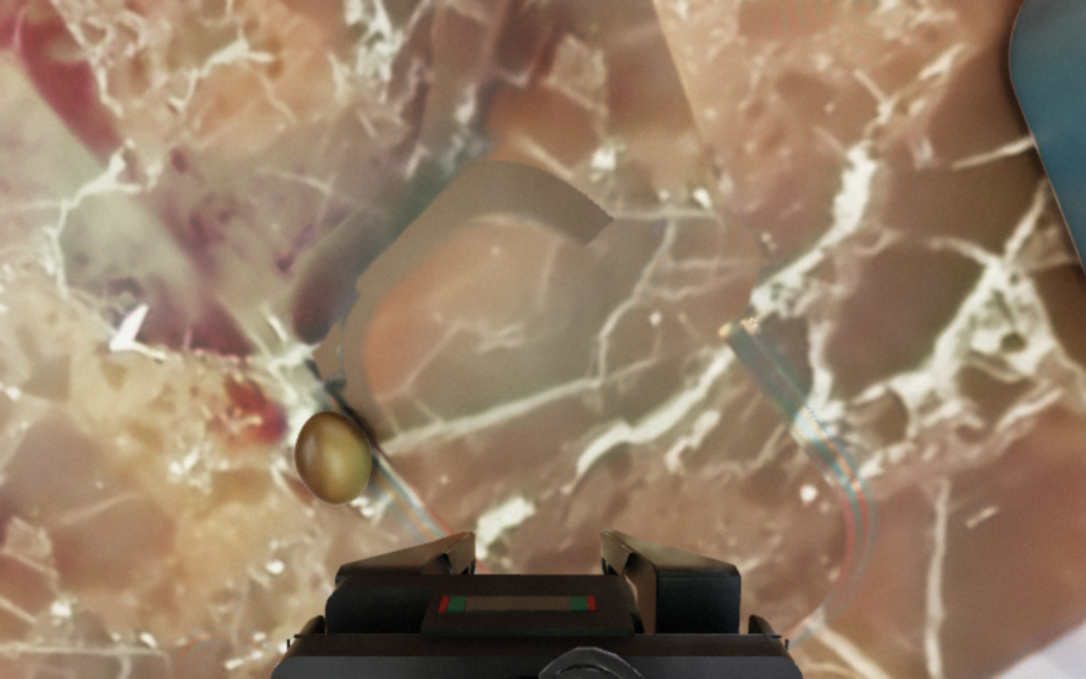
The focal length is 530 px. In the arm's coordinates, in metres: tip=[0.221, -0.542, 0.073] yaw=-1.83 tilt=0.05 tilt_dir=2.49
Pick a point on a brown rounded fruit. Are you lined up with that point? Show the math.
Brown rounded fruit: at (334, 442)
Where the gripper would land: (543, 480)
Error right in the picture ≈ -0.096 m
Error up in the picture ≈ 0.027 m
Picture right, in the arm's axes = (cos(yaw), sin(yaw)) = (cos(-1.83), sin(-1.83)) = (-0.256, -0.967)
Picture up, in the arm's axes = (-sin(yaw), cos(yaw)) = (0.967, -0.256)
Move = error right × picture right + error up × picture up = -0.096 × (-0.256, -0.967) + 0.027 × (0.967, -0.256) = (0.051, 0.086) m
Goal = tip + move = (0.221, -0.542) + (0.051, 0.086) = (0.272, -0.456) m
Length of the move = √(0.051² + 0.086²) = 0.100 m
Lined up (within 0.02 m)? 0.100 ≥ 0.02, so no
